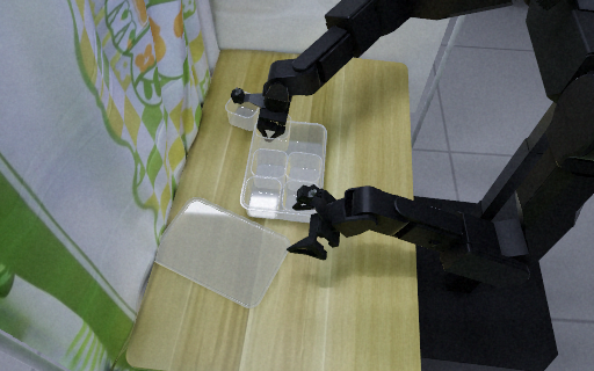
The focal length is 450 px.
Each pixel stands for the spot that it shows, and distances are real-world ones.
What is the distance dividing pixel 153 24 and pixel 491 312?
1331 millimetres

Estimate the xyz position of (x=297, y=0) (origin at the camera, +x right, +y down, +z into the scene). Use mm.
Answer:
(2, -537, 1312)

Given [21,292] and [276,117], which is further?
[276,117]

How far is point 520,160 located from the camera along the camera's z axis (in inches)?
43.47

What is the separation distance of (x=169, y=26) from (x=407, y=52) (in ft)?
2.587

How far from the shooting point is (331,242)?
2.885 ft

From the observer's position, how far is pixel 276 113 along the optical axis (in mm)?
1057

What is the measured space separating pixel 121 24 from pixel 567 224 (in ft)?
2.754

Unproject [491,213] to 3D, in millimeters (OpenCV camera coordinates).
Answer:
(556, 81, 1295)

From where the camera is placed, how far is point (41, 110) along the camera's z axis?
0.567 metres

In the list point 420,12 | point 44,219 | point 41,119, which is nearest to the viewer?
point 41,119

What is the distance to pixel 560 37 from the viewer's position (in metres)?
0.734

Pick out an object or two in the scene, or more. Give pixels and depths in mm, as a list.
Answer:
- clear container (267,165): 1186 mm
- clear storage box lid (196,254): 1035 mm

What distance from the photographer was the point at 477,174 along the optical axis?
6.984 ft

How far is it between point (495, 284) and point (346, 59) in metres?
0.577

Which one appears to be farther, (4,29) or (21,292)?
(21,292)

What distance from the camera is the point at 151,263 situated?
101.2 centimetres

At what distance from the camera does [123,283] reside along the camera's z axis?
901 millimetres
